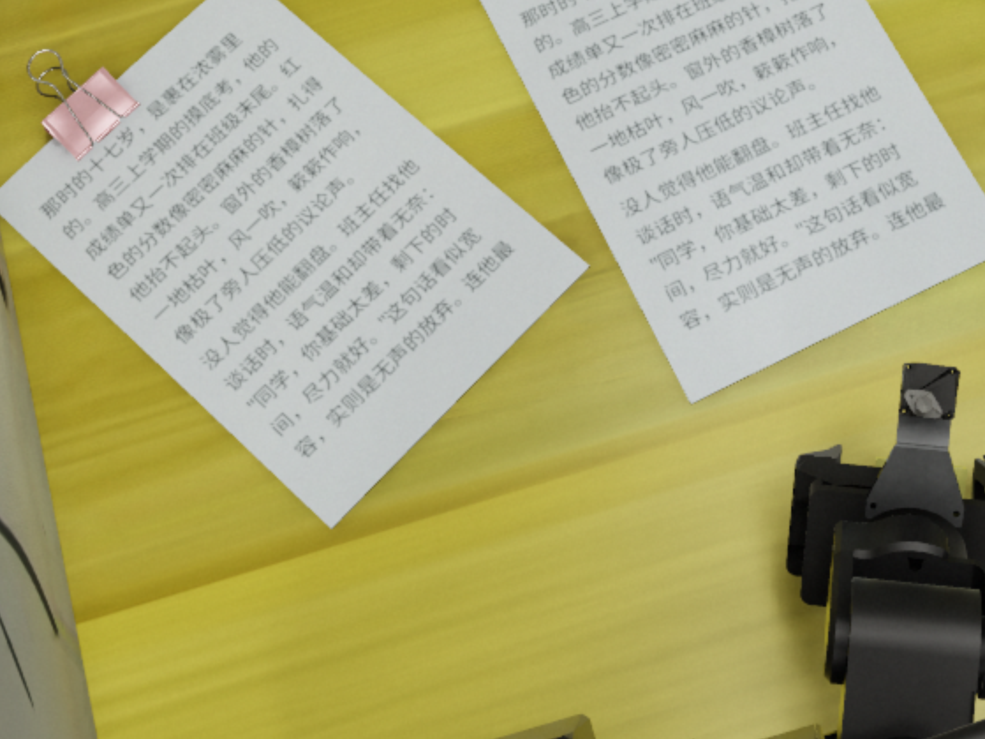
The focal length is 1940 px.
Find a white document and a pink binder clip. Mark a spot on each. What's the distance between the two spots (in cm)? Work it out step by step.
White document: pixel (323, 343), depth ≈ 110.5 cm
Pink binder clip: pixel (110, 99), depth ≈ 115.7 cm
Gap in the image plane ≈ 19.8 cm
Depth gap = 115.7 − 110.5 = 5.2 cm
Straight-line distance = √(gap in the image plane² + depth gap²) = √(19.8² + 5.2²) = 20.5 cm
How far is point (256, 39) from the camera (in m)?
1.176
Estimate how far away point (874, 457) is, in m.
1.069
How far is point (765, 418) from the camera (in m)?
1.080
